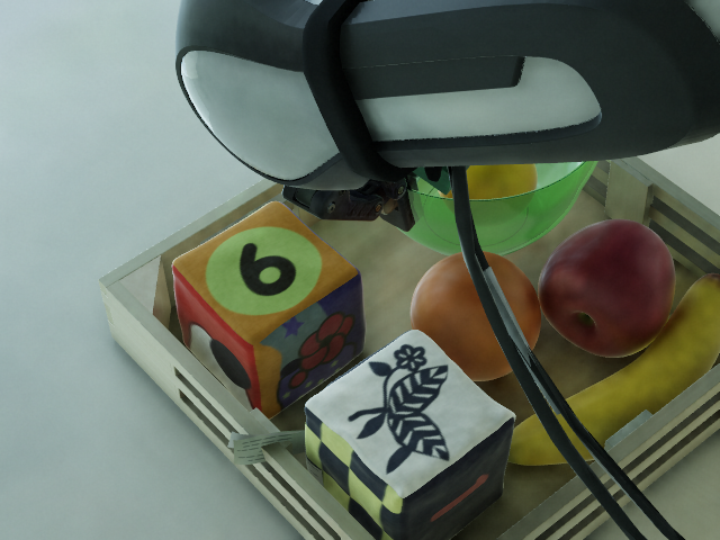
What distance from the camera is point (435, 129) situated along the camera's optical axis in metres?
0.51

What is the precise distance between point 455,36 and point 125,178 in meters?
0.60

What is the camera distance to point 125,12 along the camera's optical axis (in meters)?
1.15

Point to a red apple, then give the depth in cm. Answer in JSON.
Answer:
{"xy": [611, 315], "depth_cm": 87.5}

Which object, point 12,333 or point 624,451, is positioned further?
point 12,333

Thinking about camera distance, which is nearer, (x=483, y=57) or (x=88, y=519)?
(x=483, y=57)

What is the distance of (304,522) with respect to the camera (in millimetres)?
848

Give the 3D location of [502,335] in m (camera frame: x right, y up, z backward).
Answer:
(0.052, -0.024, -0.580)

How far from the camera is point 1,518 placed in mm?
872

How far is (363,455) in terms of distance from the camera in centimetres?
78.9

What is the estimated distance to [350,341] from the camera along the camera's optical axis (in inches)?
35.66

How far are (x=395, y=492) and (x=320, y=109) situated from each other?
0.972 ft

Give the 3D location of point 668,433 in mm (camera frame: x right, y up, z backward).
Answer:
(165, -87, -851)

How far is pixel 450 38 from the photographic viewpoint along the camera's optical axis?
47.1cm

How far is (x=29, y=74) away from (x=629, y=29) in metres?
0.75

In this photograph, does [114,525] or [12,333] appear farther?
[12,333]

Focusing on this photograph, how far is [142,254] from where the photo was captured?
92.2 cm

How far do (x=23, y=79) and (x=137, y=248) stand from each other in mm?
185

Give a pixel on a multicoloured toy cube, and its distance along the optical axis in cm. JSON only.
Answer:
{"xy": [271, 299], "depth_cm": 85.8}
